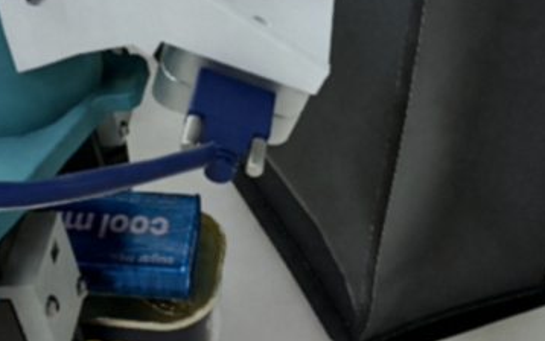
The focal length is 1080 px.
Input: camera to the surface at <492, 146> distance pls
1. 486 millimeters 2. 2127 millimeters 3. 1300 millimeters 4. 795 millimeters
Output: 1.
Input: The surface at <532, 95> is how far from the camera?
1. 465 millimeters 2. 307 millimeters 3. 202 millimeters
Output: 1.
Input: Quick one: the surface at <288, 6> nearer the lens than the surface at <535, 308>?
1. Yes 2. No
Output: 1.
